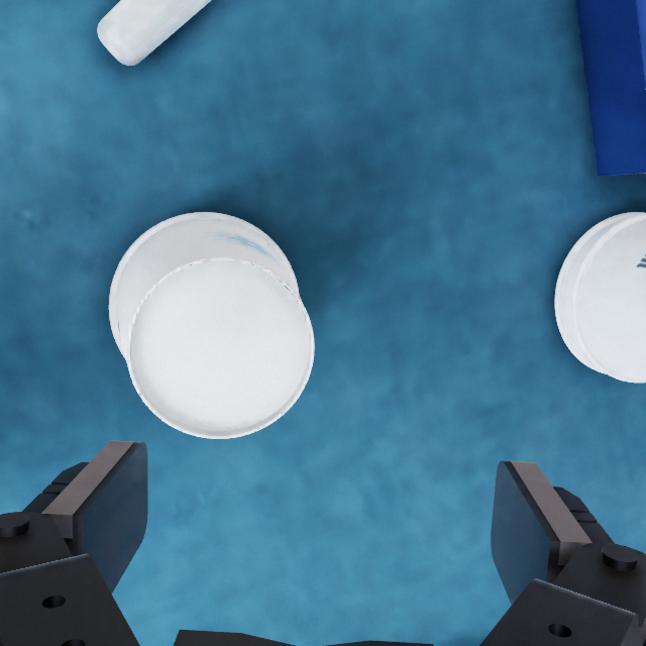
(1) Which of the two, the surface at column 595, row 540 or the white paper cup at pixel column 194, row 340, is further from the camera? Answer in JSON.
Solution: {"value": "white paper cup at pixel column 194, row 340"}
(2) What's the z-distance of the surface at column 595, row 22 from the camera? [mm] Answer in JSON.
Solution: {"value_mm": 286}
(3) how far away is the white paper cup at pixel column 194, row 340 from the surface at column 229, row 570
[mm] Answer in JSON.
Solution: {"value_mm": 144}
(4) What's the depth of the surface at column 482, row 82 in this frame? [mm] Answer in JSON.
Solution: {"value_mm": 293}
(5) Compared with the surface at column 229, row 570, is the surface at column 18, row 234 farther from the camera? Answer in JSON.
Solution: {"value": false}
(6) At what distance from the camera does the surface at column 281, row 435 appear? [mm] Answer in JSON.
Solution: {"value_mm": 300}
